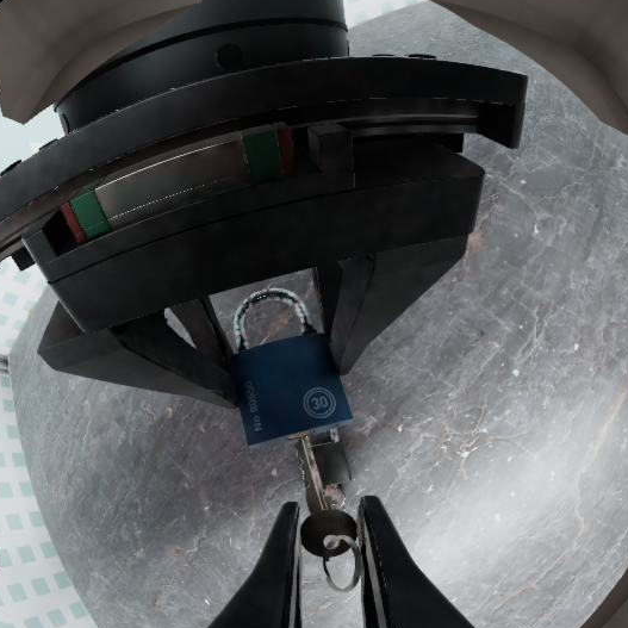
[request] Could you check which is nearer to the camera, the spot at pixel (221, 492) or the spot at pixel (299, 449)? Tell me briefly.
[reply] The spot at pixel (299, 449), I think.
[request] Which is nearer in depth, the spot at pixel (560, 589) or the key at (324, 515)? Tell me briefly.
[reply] The nearer one is the key at (324, 515).
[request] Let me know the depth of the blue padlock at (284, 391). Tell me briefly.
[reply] That's 10.3 cm.
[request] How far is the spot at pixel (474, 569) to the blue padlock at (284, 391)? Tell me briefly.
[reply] Close to 19.9 cm.
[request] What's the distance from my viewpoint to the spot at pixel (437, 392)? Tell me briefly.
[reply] I'd estimate 19.4 cm.
